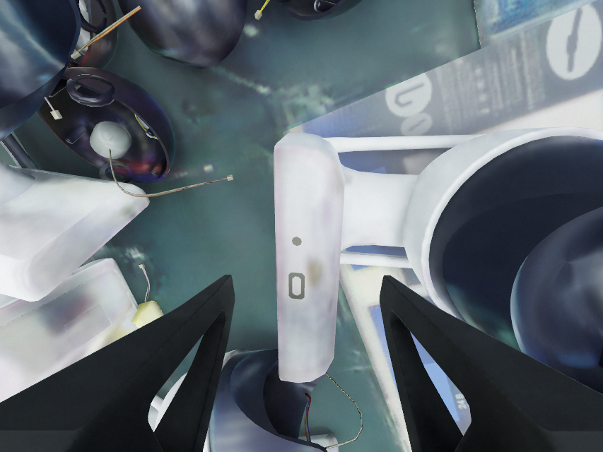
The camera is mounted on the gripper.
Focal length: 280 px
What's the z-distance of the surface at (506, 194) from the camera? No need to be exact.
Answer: Looks like 0.11 metres.
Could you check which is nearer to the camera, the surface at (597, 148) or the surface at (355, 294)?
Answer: That's the surface at (597, 148).
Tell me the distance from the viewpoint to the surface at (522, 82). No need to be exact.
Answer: 0.18 metres, roughly.
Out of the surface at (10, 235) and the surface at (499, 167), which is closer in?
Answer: It's the surface at (499, 167).
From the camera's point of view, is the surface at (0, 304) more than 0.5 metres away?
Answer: no
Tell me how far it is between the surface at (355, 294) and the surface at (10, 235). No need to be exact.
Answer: Close to 0.25 metres.
